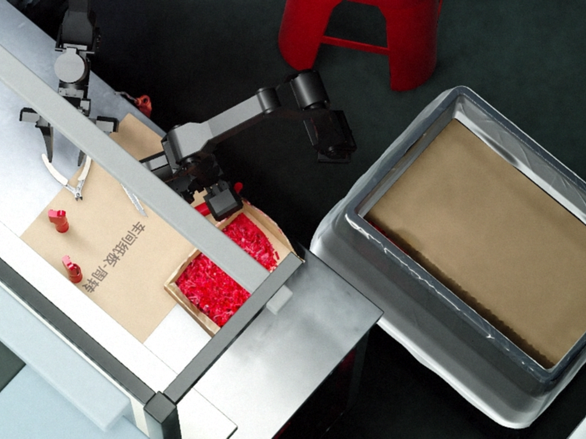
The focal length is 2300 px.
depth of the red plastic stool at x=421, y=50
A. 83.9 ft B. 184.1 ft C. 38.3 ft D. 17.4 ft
D

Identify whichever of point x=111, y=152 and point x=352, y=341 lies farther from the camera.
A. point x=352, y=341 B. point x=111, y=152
A

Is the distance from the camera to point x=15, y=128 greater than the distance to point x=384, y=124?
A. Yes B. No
B

